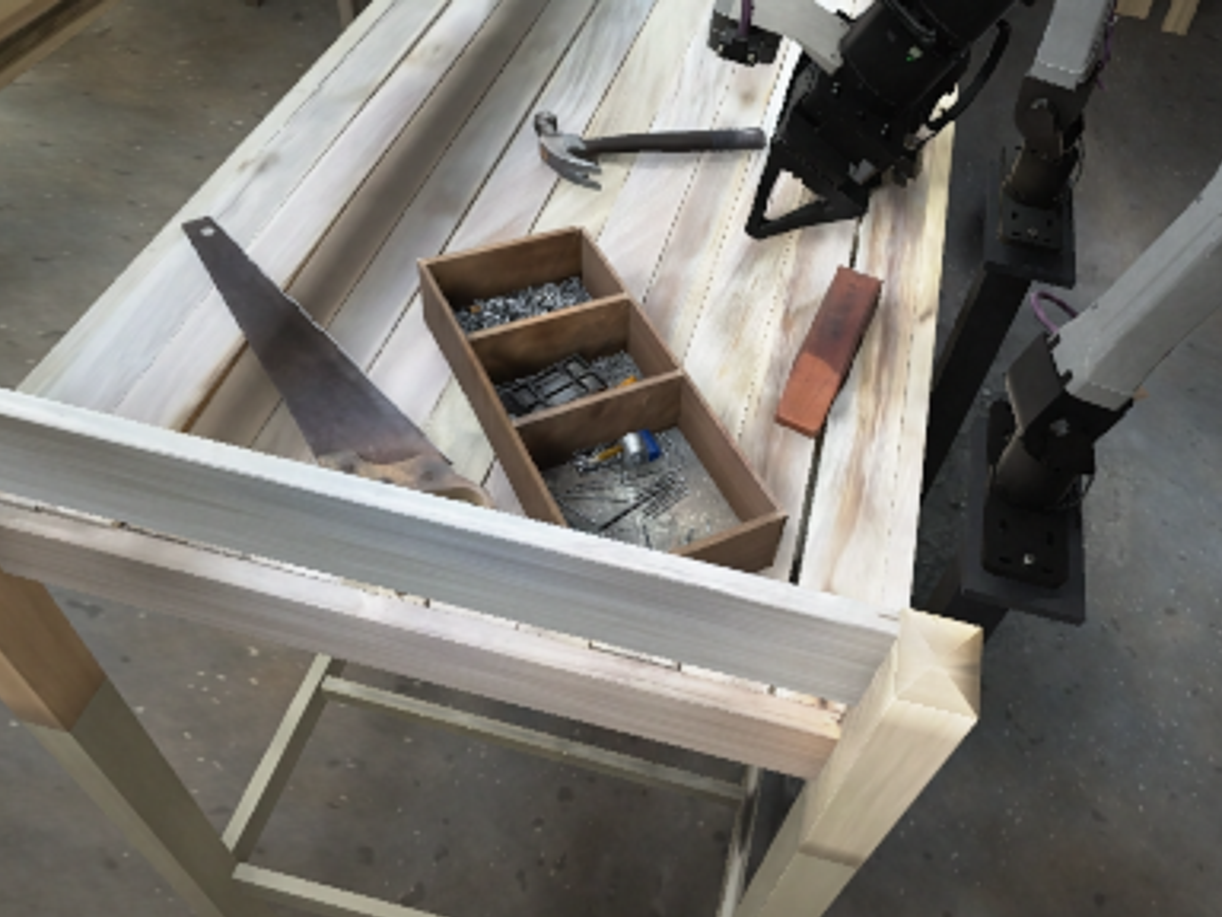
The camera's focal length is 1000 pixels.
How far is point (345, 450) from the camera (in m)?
0.829
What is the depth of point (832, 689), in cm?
69.4
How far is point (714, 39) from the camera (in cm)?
58.2
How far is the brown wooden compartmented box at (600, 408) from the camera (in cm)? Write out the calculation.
Real size: about 17.9 cm
Edges: (506, 475), (675, 356)
Size in pixels = sqrt((675 - 506)^2 + (475 - 356)^2) = 207 px
Distance from the camera = focal length * real size / size in pixels = 1000 * 17.9 / 207 = 86.5 cm
